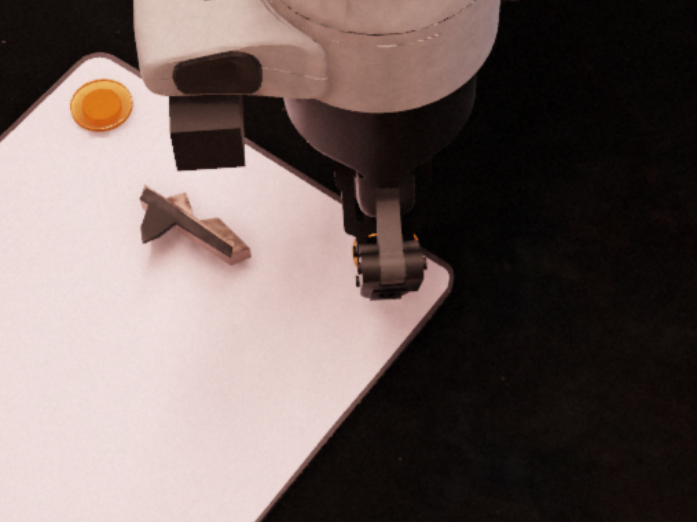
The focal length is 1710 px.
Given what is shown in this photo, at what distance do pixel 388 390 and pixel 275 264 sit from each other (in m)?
0.08

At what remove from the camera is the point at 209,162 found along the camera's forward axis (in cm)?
62.1

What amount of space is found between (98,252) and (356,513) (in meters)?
0.18

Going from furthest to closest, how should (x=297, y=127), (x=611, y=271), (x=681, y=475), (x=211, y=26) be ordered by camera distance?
(x=611, y=271) → (x=681, y=475) → (x=297, y=127) → (x=211, y=26)

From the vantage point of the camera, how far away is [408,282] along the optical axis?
67.4cm

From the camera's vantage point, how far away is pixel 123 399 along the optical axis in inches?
30.38

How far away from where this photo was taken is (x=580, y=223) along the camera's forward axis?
81.7 cm

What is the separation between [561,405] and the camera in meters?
0.77

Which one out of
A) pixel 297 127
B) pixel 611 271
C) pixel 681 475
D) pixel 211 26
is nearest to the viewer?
pixel 211 26

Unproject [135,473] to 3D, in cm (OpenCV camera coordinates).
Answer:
(-9.4, 9.3, 75.3)

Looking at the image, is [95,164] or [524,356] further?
[95,164]

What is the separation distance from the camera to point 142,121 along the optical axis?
849mm

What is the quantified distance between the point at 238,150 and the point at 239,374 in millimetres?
186

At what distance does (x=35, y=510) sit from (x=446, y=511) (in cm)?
17.9

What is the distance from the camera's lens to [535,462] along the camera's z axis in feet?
2.48

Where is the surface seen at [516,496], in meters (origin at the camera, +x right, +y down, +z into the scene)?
(0.073, 0.103, 0.747)

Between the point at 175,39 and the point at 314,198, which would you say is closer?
the point at 175,39

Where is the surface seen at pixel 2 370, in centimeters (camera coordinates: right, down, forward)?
(-15.8, 5.0, 78.0)

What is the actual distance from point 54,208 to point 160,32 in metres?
0.25

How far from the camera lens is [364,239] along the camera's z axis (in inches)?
28.04

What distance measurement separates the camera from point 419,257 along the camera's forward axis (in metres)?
0.66

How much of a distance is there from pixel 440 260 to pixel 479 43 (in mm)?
221

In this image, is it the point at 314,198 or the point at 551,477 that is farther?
the point at 314,198
